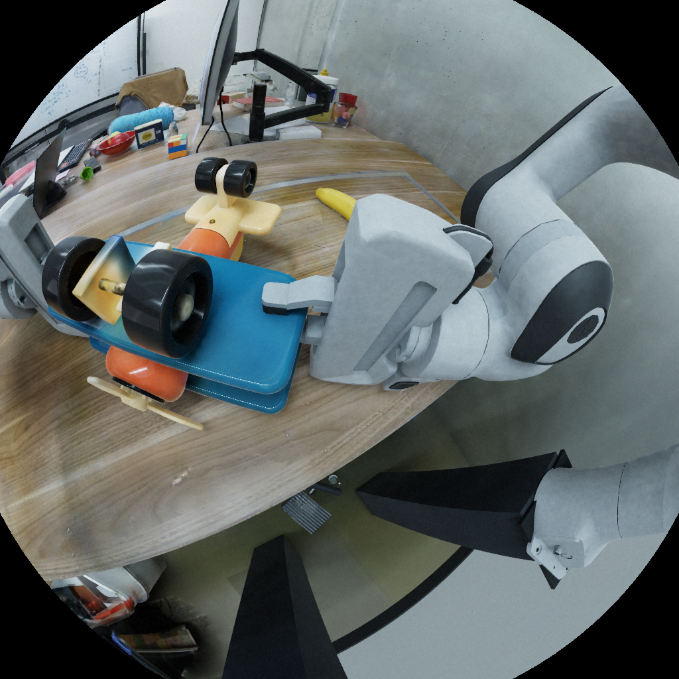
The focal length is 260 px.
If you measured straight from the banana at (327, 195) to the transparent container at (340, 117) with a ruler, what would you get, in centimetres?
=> 73.5 centimetres
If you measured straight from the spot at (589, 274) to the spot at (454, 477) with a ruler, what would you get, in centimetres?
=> 57.9 centimetres
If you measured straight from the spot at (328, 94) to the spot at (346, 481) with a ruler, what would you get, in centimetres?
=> 143.6 centimetres
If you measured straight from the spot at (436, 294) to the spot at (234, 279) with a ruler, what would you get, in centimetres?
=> 14.7 centimetres
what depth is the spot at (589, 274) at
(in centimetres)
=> 11.0 centimetres
